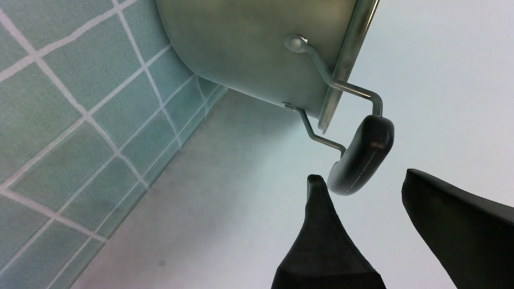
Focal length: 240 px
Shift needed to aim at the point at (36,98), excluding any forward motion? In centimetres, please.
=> 15.1 centimetres left, then 4.3 centimetres up
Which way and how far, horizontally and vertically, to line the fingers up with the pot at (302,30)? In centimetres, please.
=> 2.8 centimetres left, then 7.2 centimetres up
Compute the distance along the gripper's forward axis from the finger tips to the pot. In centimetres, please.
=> 3.2 centimetres
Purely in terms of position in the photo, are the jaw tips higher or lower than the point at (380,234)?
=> higher
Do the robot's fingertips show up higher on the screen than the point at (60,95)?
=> no
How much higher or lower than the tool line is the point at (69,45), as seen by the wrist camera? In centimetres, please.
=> 6.6 centimetres up
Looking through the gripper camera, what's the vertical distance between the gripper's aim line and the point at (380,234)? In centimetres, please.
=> 9.7 centimetres down
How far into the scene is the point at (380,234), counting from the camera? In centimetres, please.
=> 22.2 centimetres
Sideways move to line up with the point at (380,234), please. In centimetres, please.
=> 5.5 centimetres right
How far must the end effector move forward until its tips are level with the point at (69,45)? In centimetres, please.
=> 2.4 centimetres
